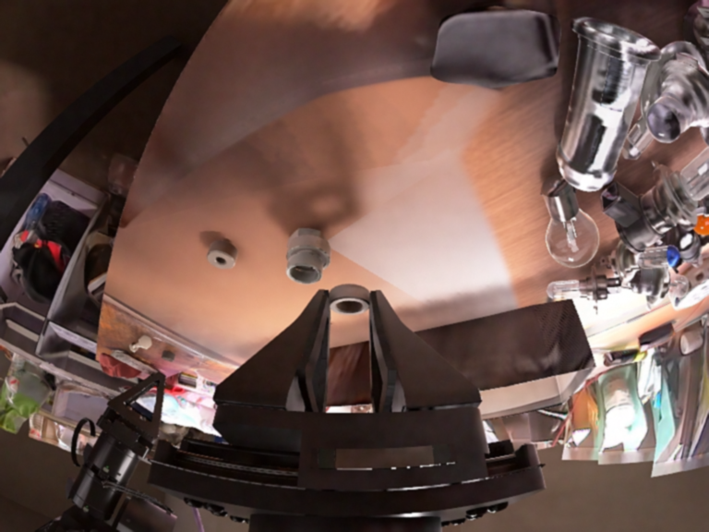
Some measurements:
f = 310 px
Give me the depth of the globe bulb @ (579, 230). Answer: ~5 in
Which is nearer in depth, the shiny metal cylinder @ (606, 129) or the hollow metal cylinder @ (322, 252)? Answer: The shiny metal cylinder
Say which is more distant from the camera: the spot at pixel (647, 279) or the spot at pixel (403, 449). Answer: The spot at pixel (647, 279)
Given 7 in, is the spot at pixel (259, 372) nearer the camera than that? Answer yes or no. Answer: Yes
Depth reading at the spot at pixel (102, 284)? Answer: ~40 in
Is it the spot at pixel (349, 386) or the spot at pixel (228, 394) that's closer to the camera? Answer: The spot at pixel (228, 394)
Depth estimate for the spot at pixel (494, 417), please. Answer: ~15 in
